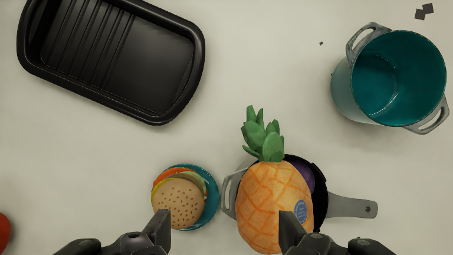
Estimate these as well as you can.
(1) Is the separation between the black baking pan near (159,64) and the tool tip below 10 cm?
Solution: no
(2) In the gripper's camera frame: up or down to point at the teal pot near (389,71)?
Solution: up
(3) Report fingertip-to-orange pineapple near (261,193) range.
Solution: 10.2 cm
